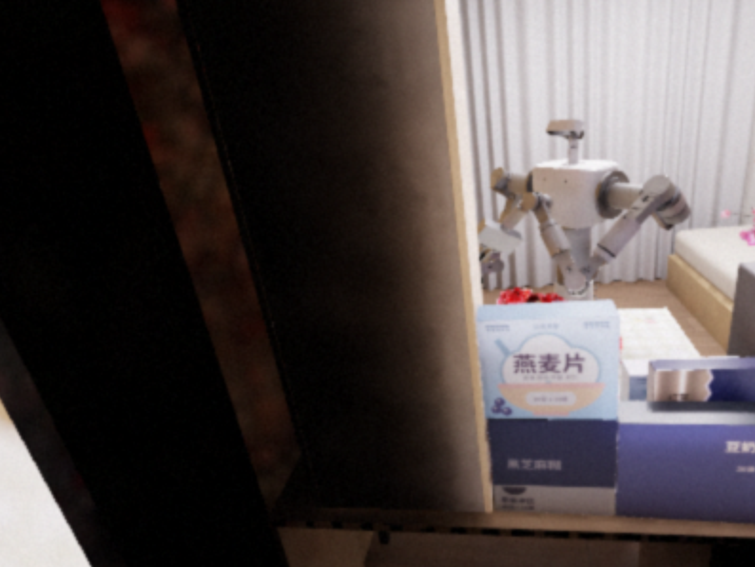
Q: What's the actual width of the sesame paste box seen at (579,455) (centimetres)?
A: In reality, the sesame paste box seen at (579,455) is 26.4 cm wide.
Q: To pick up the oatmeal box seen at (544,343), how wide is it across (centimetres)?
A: Edge to edge, the oatmeal box seen at (544,343) spans about 26.6 cm.
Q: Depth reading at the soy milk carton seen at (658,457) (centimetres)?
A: Judging by eye, the soy milk carton seen at (658,457) is 92.7 cm from the camera.
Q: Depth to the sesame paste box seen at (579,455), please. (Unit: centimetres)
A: The sesame paste box seen at (579,455) lies at roughly 96.1 cm from the camera.
